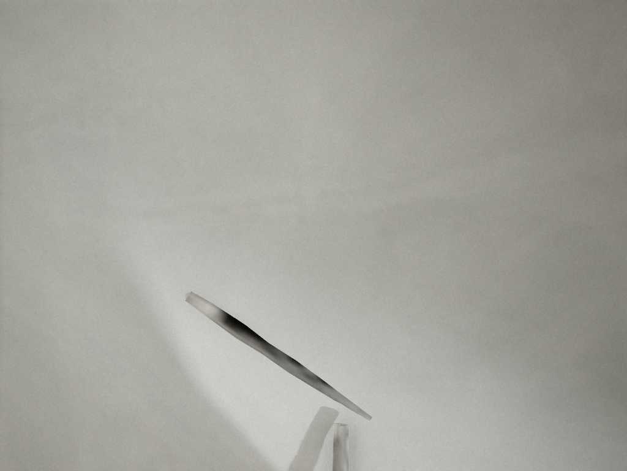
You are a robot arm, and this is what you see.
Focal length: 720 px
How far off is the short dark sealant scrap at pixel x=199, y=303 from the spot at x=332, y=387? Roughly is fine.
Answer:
2 centimeters
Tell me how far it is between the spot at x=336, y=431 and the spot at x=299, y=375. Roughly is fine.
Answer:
1 centimeter
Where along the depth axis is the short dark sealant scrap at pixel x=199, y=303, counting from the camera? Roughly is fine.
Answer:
10 centimeters
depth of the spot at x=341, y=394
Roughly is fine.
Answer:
10 centimeters
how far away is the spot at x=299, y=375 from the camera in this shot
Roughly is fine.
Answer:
10 centimeters
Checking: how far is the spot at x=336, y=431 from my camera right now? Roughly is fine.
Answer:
10 centimeters
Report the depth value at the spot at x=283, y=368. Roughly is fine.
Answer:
10 centimeters
